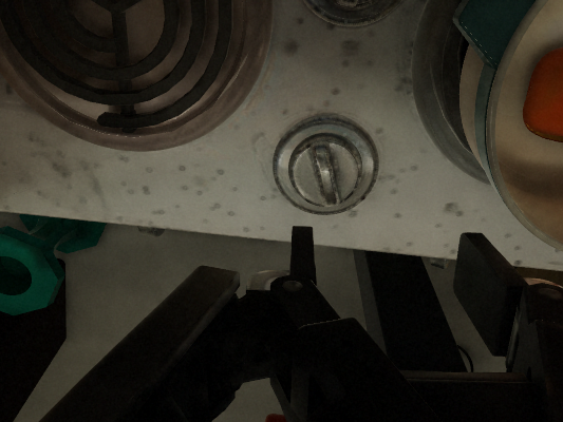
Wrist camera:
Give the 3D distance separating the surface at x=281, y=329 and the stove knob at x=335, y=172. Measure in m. 0.152 m
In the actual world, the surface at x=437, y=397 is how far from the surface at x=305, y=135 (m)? Around 0.185 m.
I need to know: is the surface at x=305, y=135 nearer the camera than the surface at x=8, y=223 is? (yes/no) yes
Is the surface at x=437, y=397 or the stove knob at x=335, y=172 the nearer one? the surface at x=437, y=397
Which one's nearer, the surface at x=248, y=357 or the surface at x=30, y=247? Closer: the surface at x=248, y=357
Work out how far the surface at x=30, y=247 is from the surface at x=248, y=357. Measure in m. About 0.688 m.
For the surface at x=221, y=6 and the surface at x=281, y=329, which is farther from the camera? I'd go with the surface at x=221, y=6.
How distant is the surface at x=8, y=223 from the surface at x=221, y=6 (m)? It comes to 0.848 m.
